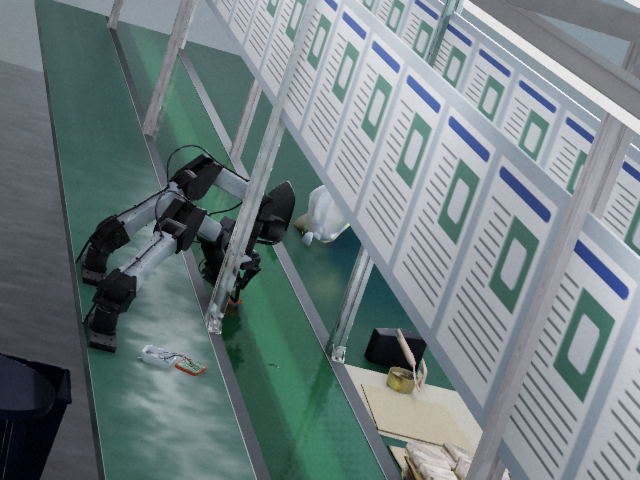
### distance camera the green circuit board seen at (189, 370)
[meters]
Roughly 4.11 m

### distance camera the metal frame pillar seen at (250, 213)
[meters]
Roughly 4.42 m

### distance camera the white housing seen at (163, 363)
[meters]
Roughly 4.08 m

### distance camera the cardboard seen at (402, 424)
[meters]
Roughly 4.26 m

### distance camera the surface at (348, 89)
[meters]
Roughly 3.77 m

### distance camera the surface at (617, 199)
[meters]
Roughly 3.13 m

